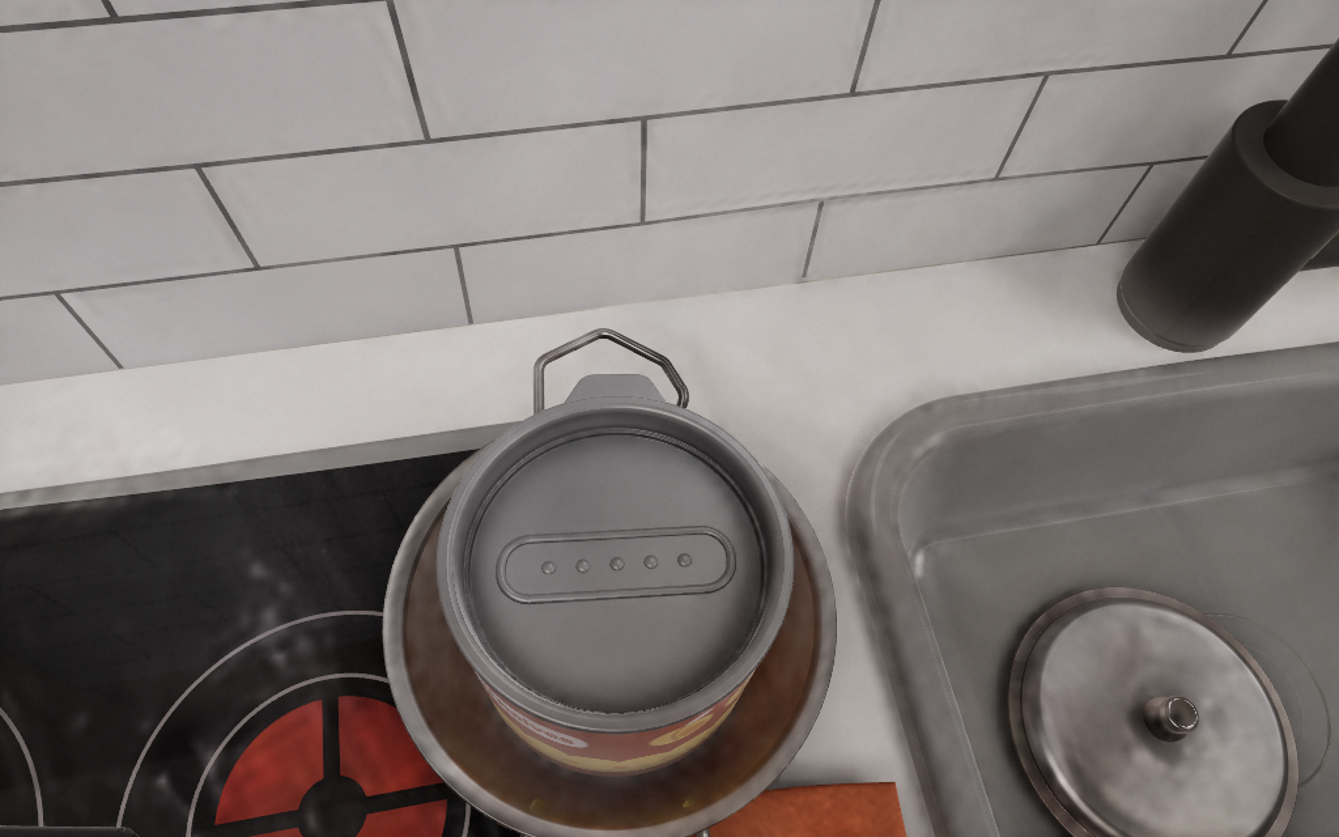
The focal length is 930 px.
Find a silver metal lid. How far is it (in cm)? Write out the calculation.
Position in the image: (1180, 757)
Edge pixels: (1008, 712), (1286, 712)
Apparent size = 1286 - 1008 = 278 px
Real size ≈ 8.8 cm
Distance from the camera = focal length * real size / apparent size = 930 * 8.8 / 278 = 29.4 cm
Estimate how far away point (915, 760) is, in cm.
21.9
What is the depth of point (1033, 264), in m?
0.294
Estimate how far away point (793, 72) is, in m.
0.213
